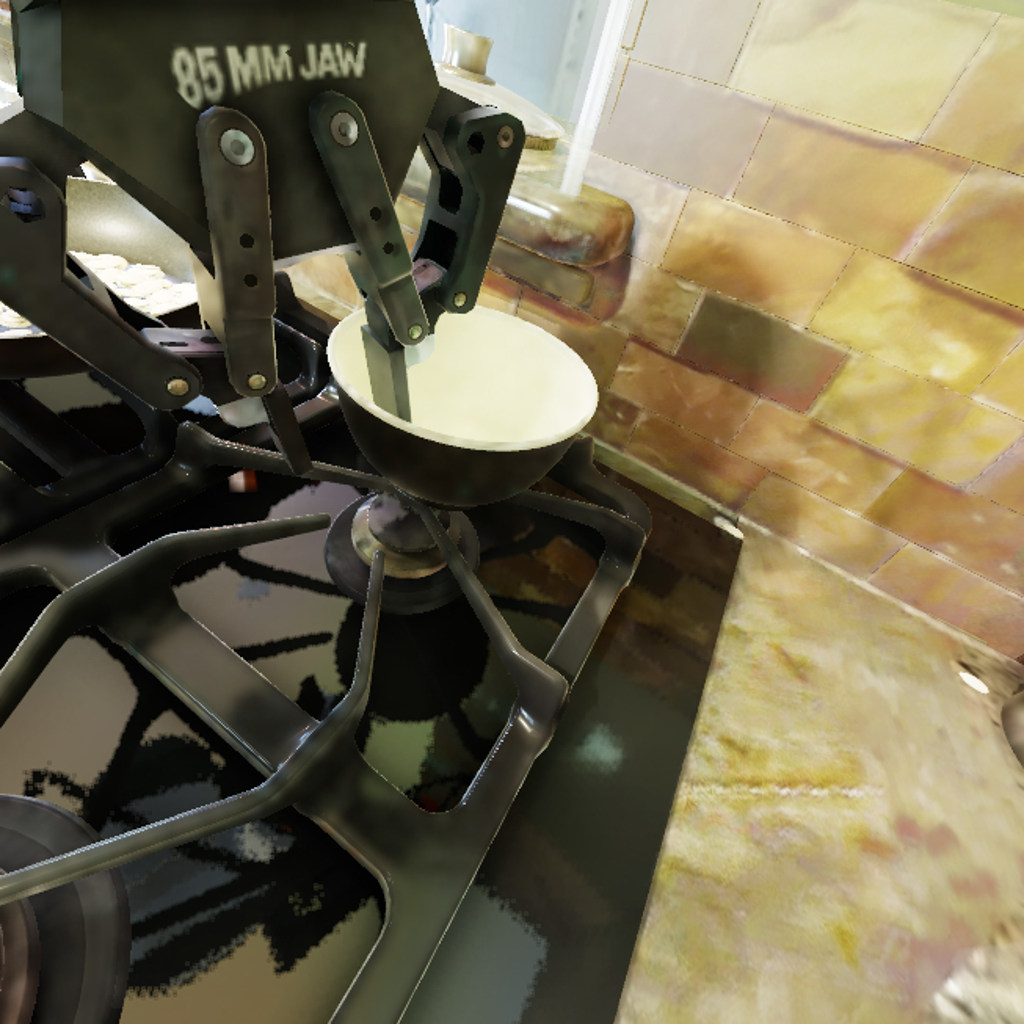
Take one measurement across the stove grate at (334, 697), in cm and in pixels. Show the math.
Actual size ~ 22.6 cm
Edges: (26, 533), (516, 794)
Size in pixels = sqrt((516 - 26)**2 + (794 - 533)**2) = 555 px
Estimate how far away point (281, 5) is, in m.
0.095
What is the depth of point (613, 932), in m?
0.175
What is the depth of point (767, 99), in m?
0.263
